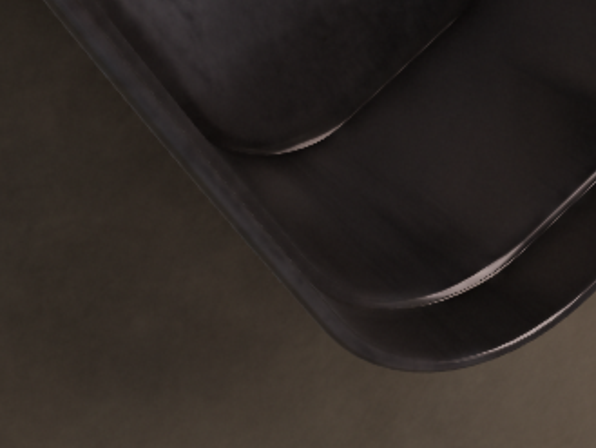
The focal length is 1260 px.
**Question:** Is the point at 517,131 set back farther from the camera than the point at 337,425? True or false?
**Answer:** False

**Question:** Give the depth of the point at 390,242 relative to the camera. Use mm. Tell me briefly.
**Answer:** The range from the camera to the point at 390,242 is 220 mm.

**Question:** How far into the scene is the point at 241,126, counting from the camera, in mm? Tell me briefly.
**Answer:** From the viewpoint of this photo, the point at 241,126 is 235 mm away.

**Question:** depth from camera for the point at 129,165
Use mm. Tell me briefly.
**Answer:** The point at 129,165 has a depth from the camera of 228 mm.

